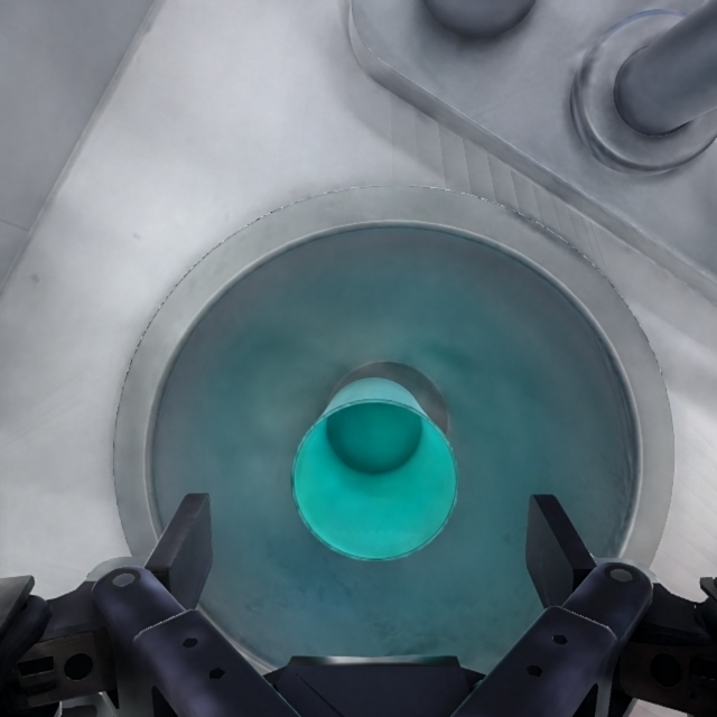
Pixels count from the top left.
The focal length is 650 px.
Give the lateral move that would center the gripper on the spot at (300,59). Measure in metres. 0.020 to the left
Teleop check — nudging the hand 0.02 metres forward, would it still be short of the teal cup? Reply YES or NO. YES.
Does the spot at (296,28) appear on the left or right relative to the tool tip? left
